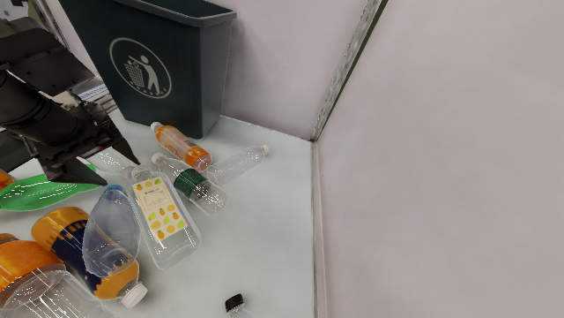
**Question:** Depth check: is the clear plastic bottle at (174, 228) in front of pixel (315, 287) from the camera's point of view?
**Answer:** Yes.

**Question:** Depth check: is pixel (148, 118) in front of pixel (62, 100) from the camera's point of view?
**Answer:** No.

**Question:** Depth check: is pixel (182, 81) in front of pixel (181, 124) from the camera's point of view?
**Answer:** Yes.

**Question:** In this picture, how far from the camera is pixel (157, 130)?
**Answer:** 507 millimeters from the camera.

**Question:** How far is it from pixel (148, 118) over to the clear plastic bottle at (174, 228)?
**Answer:** About 416 millimeters apart.

**Question:** What's the z-distance of pixel (173, 98) from the camera?
**Answer:** Roughly 489 millimeters from the viewpoint.

**Question:** distance from pixel (181, 124) to pixel (315, 287)?
**Answer:** Roughly 589 millimeters.

**Question:** Calculate the distance from pixel (182, 81) to pixel (157, 130).
**Answer:** I'd say 167 millimeters.

